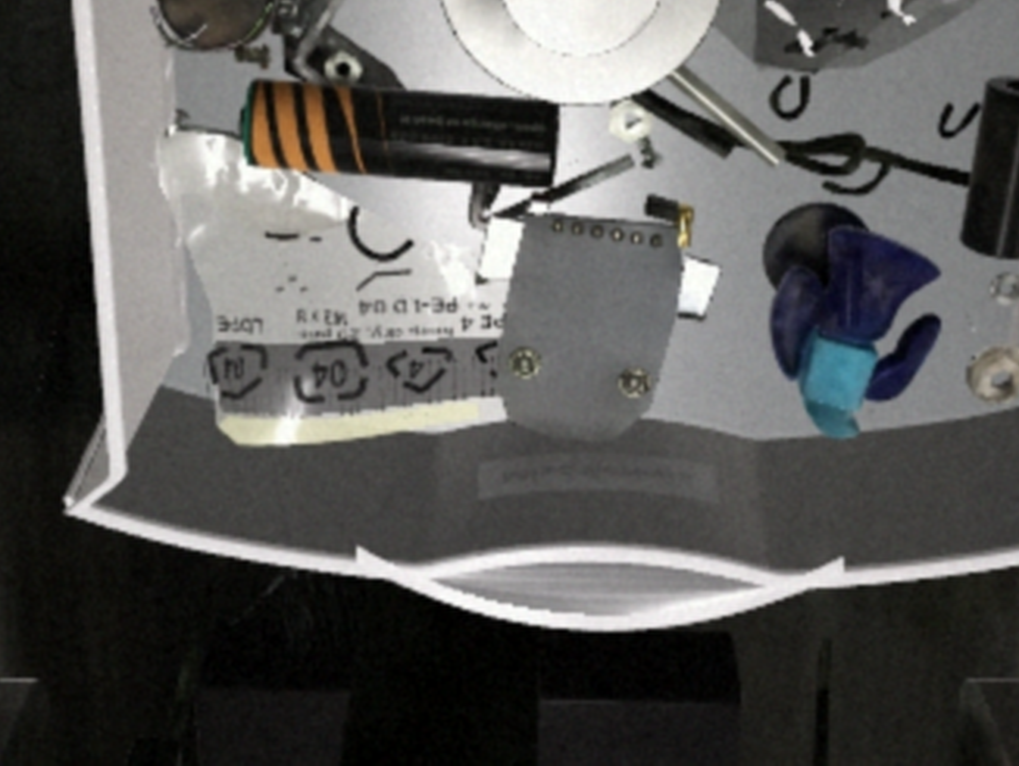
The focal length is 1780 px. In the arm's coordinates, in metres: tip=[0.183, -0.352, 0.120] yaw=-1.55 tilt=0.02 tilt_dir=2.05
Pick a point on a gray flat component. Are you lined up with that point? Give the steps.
Gray flat component: at (586, 320)
Where the gripper would land: (525, 255)
Gap right in the image ≈ 0.010 m
Gap up in the image ≈ -0.011 m
Image right, in the arm's axes = (cos(yaw), sin(yaw)) = (cos(-1.55), sin(-1.55)) = (0.021, -1.000)
Image up, in the arm's axes = (-sin(yaw), cos(yaw)) = (1.000, 0.021)
Move = gap right × image right + gap up × image up = 0.010 × (0.021, -1.000) + (-0.011) × (1.000, 0.021) = (-0.011, -0.010) m
Target = tip + move = (0.183, -0.352) + (-0.011, -0.010) = (0.172, -0.362) m
Distance to move = √((-0.011)² + (-0.010)²) = 0.015 m
Lined up (within 0.02 m)? 0.015 < 0.02, so yes
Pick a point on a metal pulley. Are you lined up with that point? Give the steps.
Metal pulley: at (617, 20)
Where the gripper would land: (525, 255)
Gap right in the image ≈ 0.014 m
Gap up in the image ≈ 0.039 m
Image right, in the arm's axes = (cos(yaw), sin(yaw)) = (cos(-1.55), sin(-1.55)) = (0.021, -1.000)
Image up, in the arm's axes = (-sin(yaw), cos(yaw)) = (1.000, 0.021)
Move = gap right × image right + gap up × image up = 0.014 × (0.021, -1.000) + 0.039 × (1.000, 0.021) = (0.039, -0.013) m
Target = tip + move = (0.183, -0.352) + (0.039, -0.013) = (0.222, -0.365) m
Distance to move = √(0.039² + (-0.013)²) = 0.041 m
Lined up (within 0.02 m)? 0.041 ≥ 0.02, so no
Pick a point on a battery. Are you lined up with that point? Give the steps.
Battery: at (373, 142)
Where the gripper would land: (525, 255)
Gap right in the image ≈ -0.024 m
Gap up in the image ≈ 0.018 m
Image right, in the arm's axes = (cos(yaw), sin(yaw)) = (cos(-1.55), sin(-1.55)) = (0.021, -1.000)
Image up, in the arm's axes = (-sin(yaw), cos(yaw)) = (1.000, 0.021)
Move = gap right × image right + gap up × image up = -0.024 × (0.021, -1.000) + 0.018 × (1.000, 0.021) = (0.017, 0.024) m
Target = tip + move = (0.183, -0.352) + (0.017, 0.024) = (0.200, -0.328) m
Distance to move = √(0.017² + 0.024²) = 0.029 m
Lined up (within 0.02 m)? 0.029 ≥ 0.02, so no
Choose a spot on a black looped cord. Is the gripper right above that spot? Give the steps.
Black looped cord: at (845, 145)
Where the gripper would land: (525, 255)
Gap right in the image ≈ 0.051 m
Gap up in the image ≈ 0.015 m
Image right, in the arm's axes = (cos(yaw), sin(yaw)) = (cos(-1.55), sin(-1.55)) = (0.021, -1.000)
Image up, in the arm's axes = (-sin(yaw), cos(yaw)) = (1.000, 0.021)
Move = gap right × image right + gap up × image up = 0.051 × (0.021, -1.000) + 0.015 × (1.000, 0.021) = (0.016, -0.051) m
Target = tip + move = (0.183, -0.352) + (0.016, -0.051) = (0.199, -0.403) m
Distance to move = √(0.016² + (-0.051)²) = 0.053 m
Lined up (within 0.02 m)? 0.053 ≥ 0.02, so no
